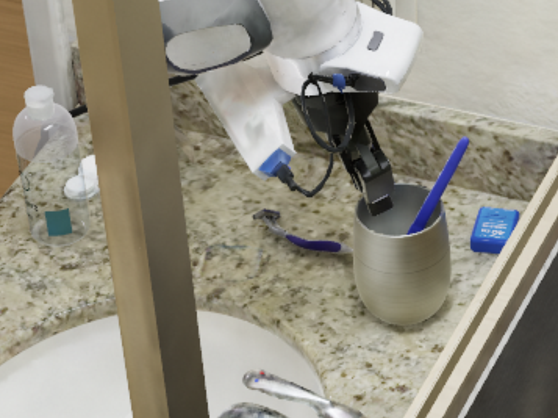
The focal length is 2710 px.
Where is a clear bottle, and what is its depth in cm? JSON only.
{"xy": [53, 152], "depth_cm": 246.1}
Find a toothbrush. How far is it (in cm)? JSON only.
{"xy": [414, 229], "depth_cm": 240.0}
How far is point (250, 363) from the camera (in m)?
2.505
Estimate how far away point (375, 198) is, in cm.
234.5
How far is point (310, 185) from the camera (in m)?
2.595
